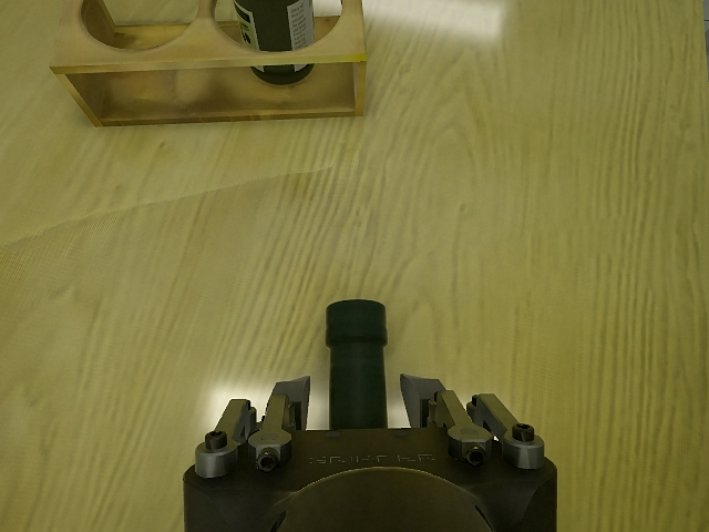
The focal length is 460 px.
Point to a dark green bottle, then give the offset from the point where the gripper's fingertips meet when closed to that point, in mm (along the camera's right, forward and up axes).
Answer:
(363, 389), offset (4, -17, 0)

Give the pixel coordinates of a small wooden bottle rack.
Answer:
[108,84]

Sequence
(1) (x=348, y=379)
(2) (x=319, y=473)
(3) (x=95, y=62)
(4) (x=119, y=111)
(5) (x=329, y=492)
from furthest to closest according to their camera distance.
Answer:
(4) (x=119, y=111) → (3) (x=95, y=62) → (1) (x=348, y=379) → (2) (x=319, y=473) → (5) (x=329, y=492)

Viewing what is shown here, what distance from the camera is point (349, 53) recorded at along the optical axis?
267 mm

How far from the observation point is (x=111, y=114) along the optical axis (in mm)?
303

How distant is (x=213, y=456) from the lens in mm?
109

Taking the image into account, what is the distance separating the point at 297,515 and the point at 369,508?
0.051 feet

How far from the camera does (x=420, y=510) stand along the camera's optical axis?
0.075m

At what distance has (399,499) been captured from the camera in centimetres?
7.8

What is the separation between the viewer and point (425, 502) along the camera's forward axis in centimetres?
7.8

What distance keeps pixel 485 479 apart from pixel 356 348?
117 mm

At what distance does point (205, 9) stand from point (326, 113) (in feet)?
0.307

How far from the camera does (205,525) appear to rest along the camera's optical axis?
104 mm

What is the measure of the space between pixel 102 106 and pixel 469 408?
0.972ft

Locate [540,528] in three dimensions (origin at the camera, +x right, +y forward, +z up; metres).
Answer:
(0.043, 0.107, -0.061)

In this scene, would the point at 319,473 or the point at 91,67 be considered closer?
the point at 319,473

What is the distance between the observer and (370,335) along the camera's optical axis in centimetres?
22.3

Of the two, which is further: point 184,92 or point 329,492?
point 184,92

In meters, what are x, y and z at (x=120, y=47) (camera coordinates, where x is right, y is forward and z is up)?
(-0.165, 0.324, 0.154)
